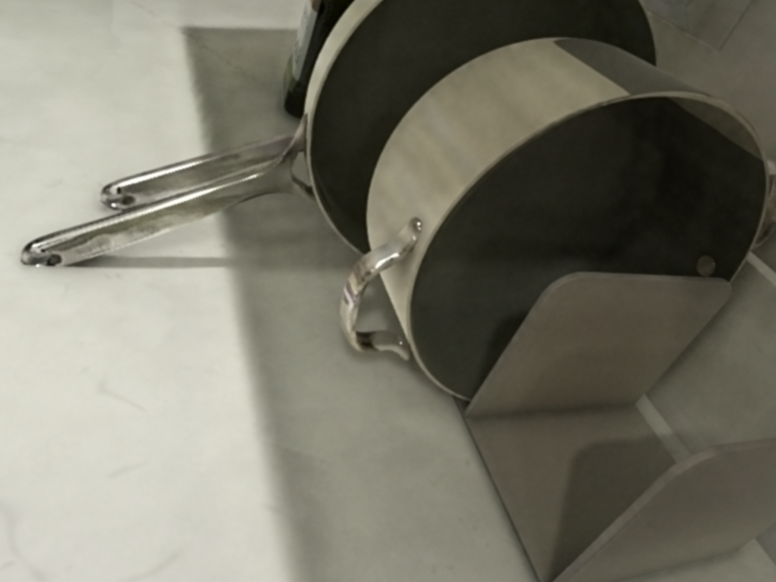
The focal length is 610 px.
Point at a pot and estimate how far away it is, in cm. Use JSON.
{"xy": [691, 181], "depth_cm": 48.3}
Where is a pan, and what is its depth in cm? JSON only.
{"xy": [179, 173], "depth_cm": 51.9}
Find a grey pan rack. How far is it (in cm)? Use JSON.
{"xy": [572, 383], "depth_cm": 46.3}
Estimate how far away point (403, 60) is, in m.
0.510
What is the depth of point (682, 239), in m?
0.497
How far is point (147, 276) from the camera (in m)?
0.465
